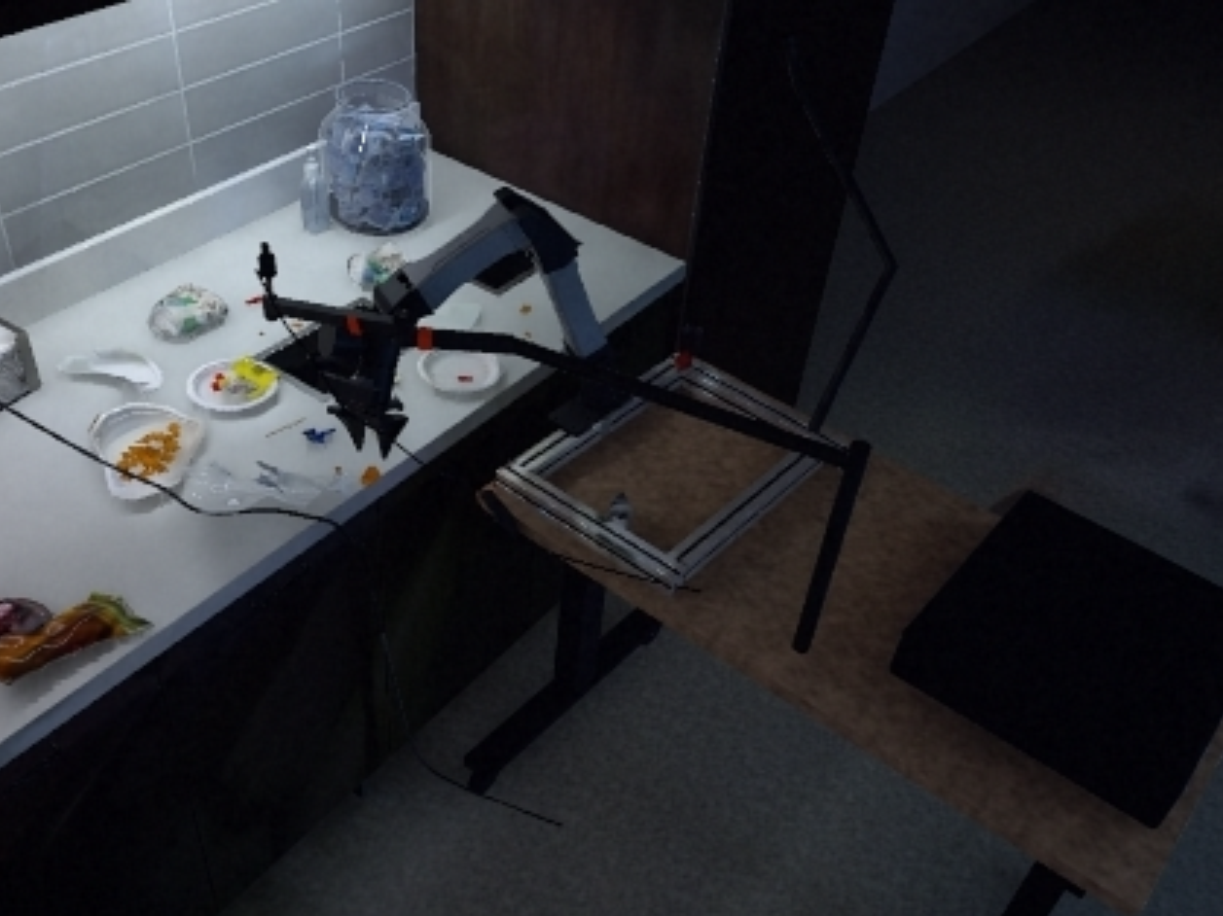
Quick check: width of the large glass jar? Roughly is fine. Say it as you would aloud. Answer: Twenty-one centimetres
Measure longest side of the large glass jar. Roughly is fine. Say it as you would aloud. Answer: Thirty-one centimetres
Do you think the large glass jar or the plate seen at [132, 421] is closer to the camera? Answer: The plate
